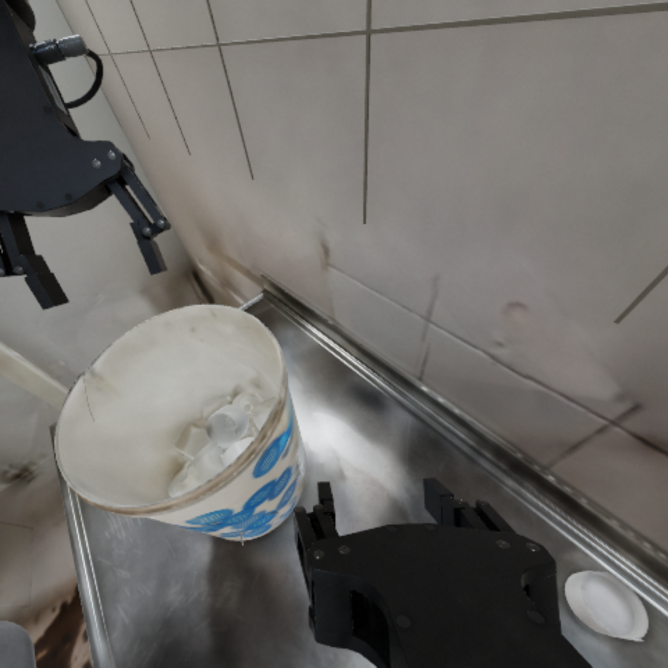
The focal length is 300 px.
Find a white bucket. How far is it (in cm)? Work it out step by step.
Pixel: (114, 425)
Edges: (71, 386), (301, 439)
Apparent span = √((301 - 71)² + (439 - 386)²) = 236 px
Actual span ≈ 25.6 cm
Depth = focal length · actual span / apparent span = 300 · 25.6 / 236 = 32.5 cm
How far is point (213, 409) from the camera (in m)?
0.47
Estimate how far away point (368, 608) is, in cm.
10.6
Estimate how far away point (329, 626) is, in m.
0.10
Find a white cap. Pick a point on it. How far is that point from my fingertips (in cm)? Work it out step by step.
Where the fingertips would meet: pixel (378, 497), depth ≈ 17.5 cm
White cap: pixel (624, 621), depth ≈ 31.0 cm
Forward = object depth - fingertip depth = 31.0 - 17.5 = 13.5 cm
Right of the fingertips ≈ 29.4 cm
Down from the fingertips ≈ 20.4 cm
Distance = √(forward² + right² + down²) = √(13.5² + 29.4² + 20.4²) = 38.2 cm
